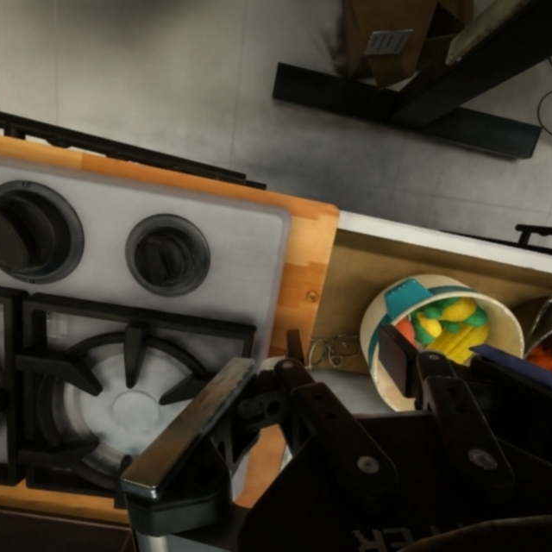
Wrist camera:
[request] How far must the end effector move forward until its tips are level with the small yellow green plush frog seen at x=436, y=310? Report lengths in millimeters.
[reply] About 94 mm.
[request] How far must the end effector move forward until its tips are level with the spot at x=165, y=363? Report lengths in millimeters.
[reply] About 23 mm.
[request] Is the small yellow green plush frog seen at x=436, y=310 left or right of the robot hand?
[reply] Going by the photo, right.
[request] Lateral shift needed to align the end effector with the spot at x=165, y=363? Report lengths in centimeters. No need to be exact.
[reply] 11 cm to the left to line up with the spot at x=165, y=363.
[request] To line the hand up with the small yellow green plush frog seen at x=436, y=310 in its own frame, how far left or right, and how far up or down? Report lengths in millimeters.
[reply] To center the small yellow green plush frog seen at x=436, y=310 on the tool axis, the gripper moves 106 mm to the right and 17 mm down.
